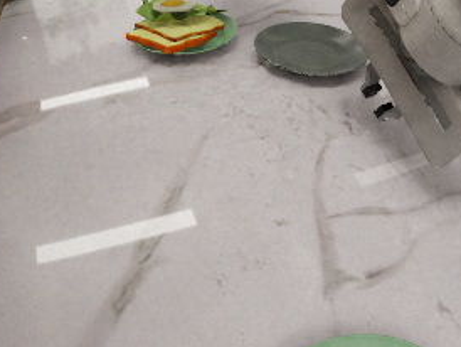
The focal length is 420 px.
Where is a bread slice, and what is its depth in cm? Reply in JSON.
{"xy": [192, 27], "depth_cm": 65.5}
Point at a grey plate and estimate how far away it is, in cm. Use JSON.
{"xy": [313, 39], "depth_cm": 67.7}
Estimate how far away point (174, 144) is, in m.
0.488
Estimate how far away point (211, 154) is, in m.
0.473
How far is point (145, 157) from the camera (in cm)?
47.1
